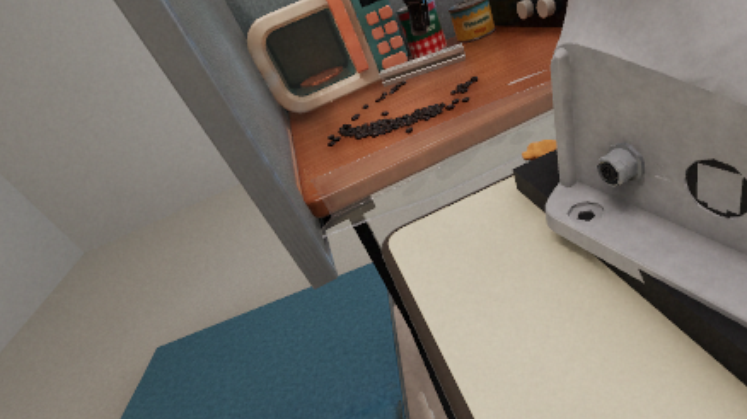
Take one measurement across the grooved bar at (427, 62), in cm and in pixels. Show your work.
Real size ≈ 13.1 cm
Edge pixels: (382, 78), (463, 51)
Size in pixels = √((463 − 382)² + (78 − 51)²) = 85 px
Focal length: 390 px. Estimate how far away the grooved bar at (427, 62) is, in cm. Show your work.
Depth = focal length × real size ÷ size in pixels = 390 × 13.1 ÷ 85 = 60.1 cm
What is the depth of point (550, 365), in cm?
15.9
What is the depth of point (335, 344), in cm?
115.6
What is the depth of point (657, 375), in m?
0.142
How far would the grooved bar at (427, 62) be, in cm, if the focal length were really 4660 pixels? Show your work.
Depth = focal length × real size ÷ size in pixels = 4660 × 13.1 ÷ 85 = 718.2 cm
